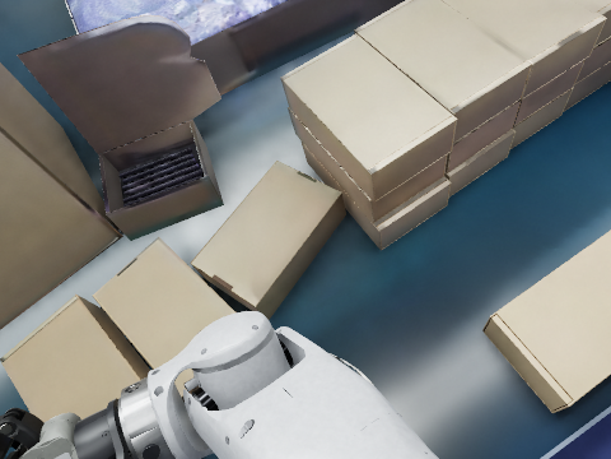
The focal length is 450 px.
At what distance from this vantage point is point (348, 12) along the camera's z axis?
788mm

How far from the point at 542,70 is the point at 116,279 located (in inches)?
22.89

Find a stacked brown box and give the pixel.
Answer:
(392, 128)

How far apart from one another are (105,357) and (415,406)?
0.361m

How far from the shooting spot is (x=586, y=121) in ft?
2.104

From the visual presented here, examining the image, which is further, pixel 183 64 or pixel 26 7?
pixel 26 7

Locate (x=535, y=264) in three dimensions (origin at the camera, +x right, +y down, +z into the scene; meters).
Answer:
(0.290, 0.044, 0.555)

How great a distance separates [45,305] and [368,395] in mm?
544

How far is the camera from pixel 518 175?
62.0 centimetres

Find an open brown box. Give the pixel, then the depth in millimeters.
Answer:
(112,101), 641 millimeters

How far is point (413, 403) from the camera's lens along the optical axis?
506 millimetres

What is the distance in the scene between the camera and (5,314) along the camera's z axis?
2.110ft

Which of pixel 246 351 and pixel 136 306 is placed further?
pixel 136 306

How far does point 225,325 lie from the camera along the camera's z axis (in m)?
0.382

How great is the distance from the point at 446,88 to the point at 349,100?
0.110m

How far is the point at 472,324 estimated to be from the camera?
53.5 cm

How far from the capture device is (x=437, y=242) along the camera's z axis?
0.594m

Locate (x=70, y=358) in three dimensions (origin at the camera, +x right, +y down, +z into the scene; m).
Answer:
(-0.274, 0.151, 0.544)

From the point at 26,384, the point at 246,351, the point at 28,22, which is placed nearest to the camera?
the point at 246,351

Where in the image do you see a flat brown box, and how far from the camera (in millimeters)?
[266, 254], 567 millimeters
